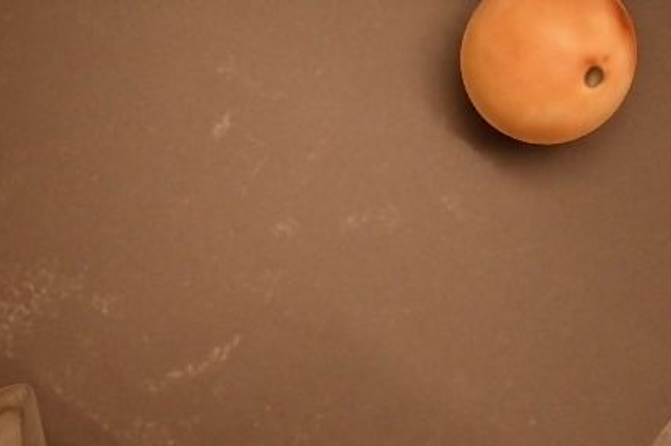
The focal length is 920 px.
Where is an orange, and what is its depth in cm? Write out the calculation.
Position in the image: (579, 63)
Opposite edges: (462, 71), (634, 71)
Size in pixels = 634 − 462 = 172 px
Actual size ≈ 5.3 cm
Depth = focal length × actual size / size in pixels = 920 × 5.3 / 172 = 28.3 cm
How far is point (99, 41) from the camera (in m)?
0.308
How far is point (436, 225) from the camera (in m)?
0.318
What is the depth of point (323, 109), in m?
0.315
